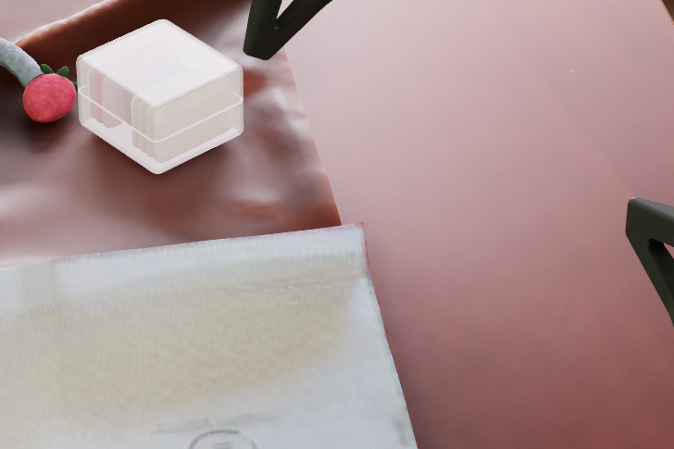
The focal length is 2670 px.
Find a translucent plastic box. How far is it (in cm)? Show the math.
Position in the image: (180, 97)
Edge pixels: (88, 128), (235, 62)
Size in the image = sqrt((235 - 88)**2 + (128 - 62)**2) = 161 px
Actual size ~ 7.0 cm
Distance from the camera = focal length * actual size / size in the image = 2670 * 7.0 / 161 = 116.1 cm
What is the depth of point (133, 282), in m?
1.026
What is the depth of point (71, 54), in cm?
118.3
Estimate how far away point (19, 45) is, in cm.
117.7
